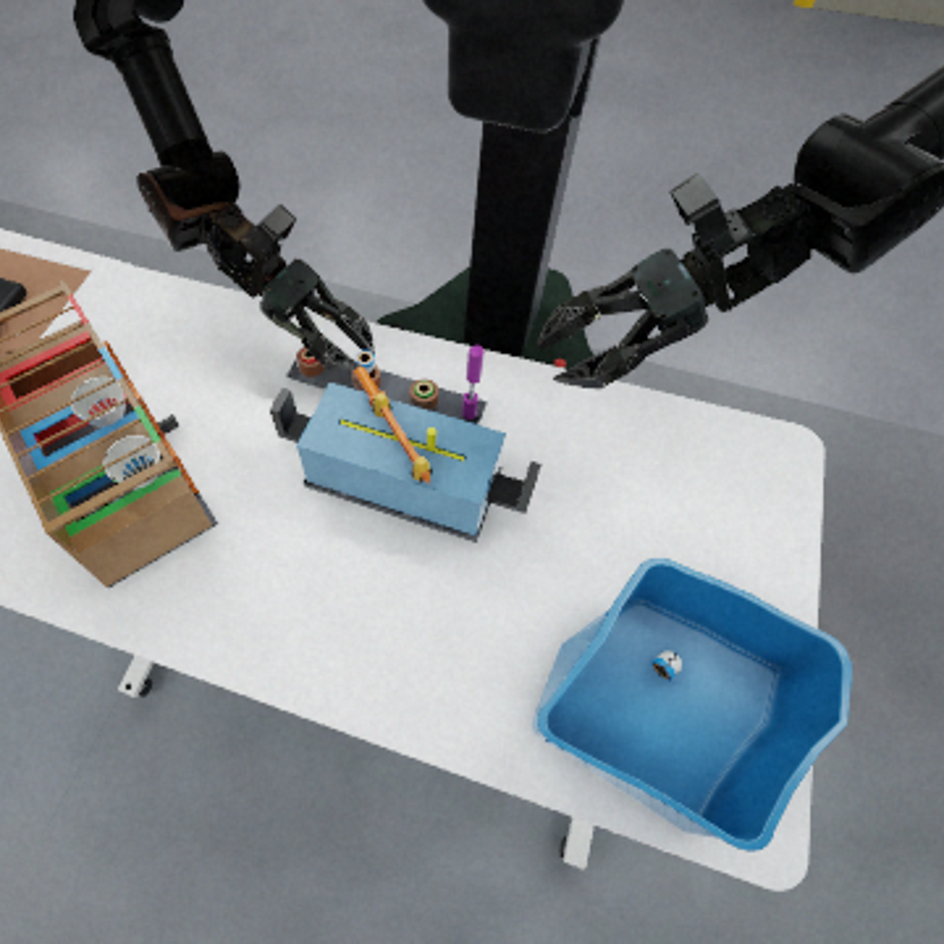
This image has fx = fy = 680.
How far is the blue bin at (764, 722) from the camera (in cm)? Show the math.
Actual size ≈ 25.8 cm
Edge pixels: (631, 796), (759, 598)
Apparent size = √((759 − 631)² + (796 − 598)²) = 236 px
Depth = focal length × actual size ÷ apparent size = 680 × 25.8 ÷ 236 = 74.3 cm
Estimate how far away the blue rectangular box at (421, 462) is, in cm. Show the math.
Actual size ≈ 35.0 cm
Edge pixels: (270, 415), (531, 497)
Apparent size = √((531 − 270)² + (497 − 415)²) = 274 px
Depth = focal length × actual size ÷ apparent size = 680 × 35.0 ÷ 274 = 86.9 cm
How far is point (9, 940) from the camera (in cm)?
136.2
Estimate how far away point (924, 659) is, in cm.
156.0
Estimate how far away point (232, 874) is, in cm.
140.3
